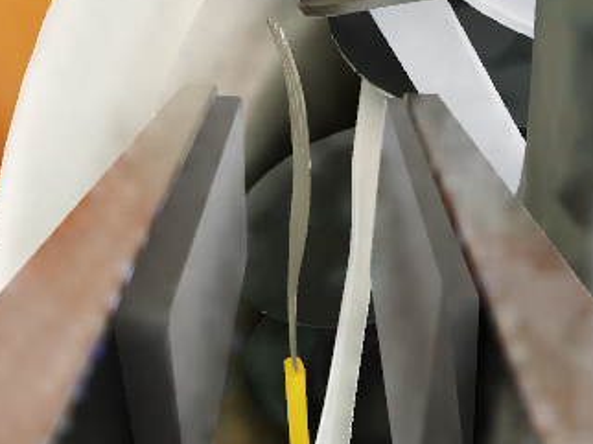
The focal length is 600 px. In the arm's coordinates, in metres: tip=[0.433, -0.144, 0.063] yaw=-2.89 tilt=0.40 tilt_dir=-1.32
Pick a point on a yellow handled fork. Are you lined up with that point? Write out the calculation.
Yellow handled fork: pixel (302, 172)
Where the gripper would land: (309, 172)
Gap right in the image: about -0.001 m
Gap up in the image: about -0.001 m
Image right, in the arm's axes = (cos(yaw), sin(yaw)) = (cos(-2.89), sin(-2.89)) = (-0.969, -0.249)
Image up, in the arm's axes = (-sin(yaw), cos(yaw)) = (0.249, -0.969)
Move = gap right * image right + gap up * image up = -0.001 * (-0.969, -0.249) + (-0.001) * (0.249, -0.969) = (0.001, 0.001) m
Target = tip + move = (0.433, -0.144) + (0.001, 0.001) = (0.434, -0.143) m
Length of the move = sqrt(0.001^2 + 0.001^2) = 0.001 m
Lined up (within 0.02 m)? 0.001 < 0.02, so yes
